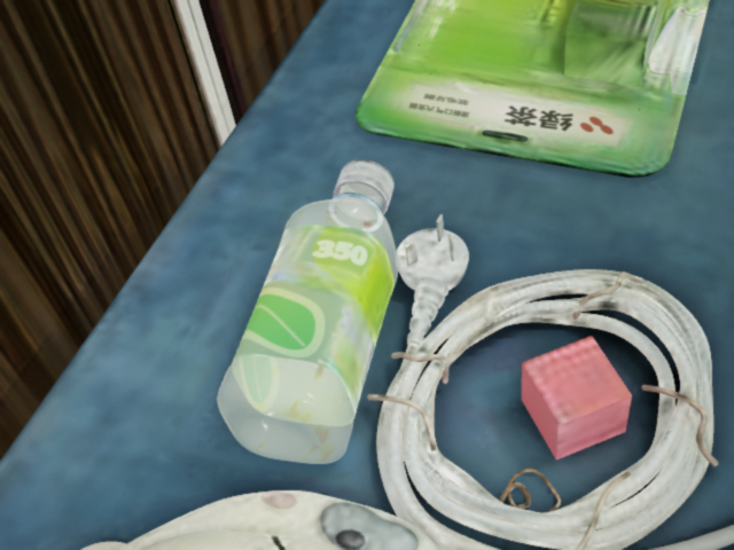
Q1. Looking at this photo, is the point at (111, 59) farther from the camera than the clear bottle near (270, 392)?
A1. yep

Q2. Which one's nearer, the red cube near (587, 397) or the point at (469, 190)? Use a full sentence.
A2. Between the point at (469, 190) and the red cube near (587, 397), the nearer to the camera turns out to be the red cube near (587, 397).

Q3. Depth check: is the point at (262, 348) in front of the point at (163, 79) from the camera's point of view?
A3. yep

